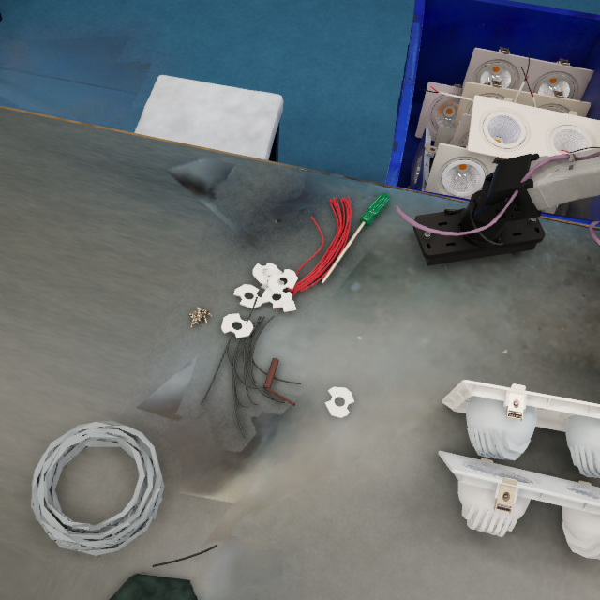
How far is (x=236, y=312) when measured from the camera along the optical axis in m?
1.089

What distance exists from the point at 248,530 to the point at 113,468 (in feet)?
0.649

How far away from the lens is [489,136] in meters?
1.404

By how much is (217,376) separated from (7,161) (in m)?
0.545

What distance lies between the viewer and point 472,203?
1.078 meters

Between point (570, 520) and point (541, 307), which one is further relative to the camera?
point (541, 307)

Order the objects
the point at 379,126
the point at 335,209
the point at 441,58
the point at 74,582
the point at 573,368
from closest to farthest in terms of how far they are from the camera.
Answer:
the point at 74,582 → the point at 573,368 → the point at 335,209 → the point at 441,58 → the point at 379,126

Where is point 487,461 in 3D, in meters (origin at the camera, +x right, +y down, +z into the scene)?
(0.252, 0.218, 0.970)

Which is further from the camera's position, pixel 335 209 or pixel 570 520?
pixel 335 209

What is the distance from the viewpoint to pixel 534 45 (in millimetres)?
1638

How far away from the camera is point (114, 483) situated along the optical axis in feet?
3.098

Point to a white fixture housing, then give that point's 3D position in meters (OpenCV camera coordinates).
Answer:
[508, 430], at (0.261, 0.164, 0.901)

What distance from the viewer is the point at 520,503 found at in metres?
0.869

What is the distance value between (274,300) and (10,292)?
39.8 centimetres

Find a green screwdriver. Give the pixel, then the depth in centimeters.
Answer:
[374,211], 118.0 centimeters

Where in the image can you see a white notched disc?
(340, 390)

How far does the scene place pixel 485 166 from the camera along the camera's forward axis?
142.3 cm

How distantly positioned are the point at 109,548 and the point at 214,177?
0.621 metres

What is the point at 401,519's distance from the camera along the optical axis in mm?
938

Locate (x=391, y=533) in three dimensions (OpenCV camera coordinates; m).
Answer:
(0.118, 0.301, 0.928)
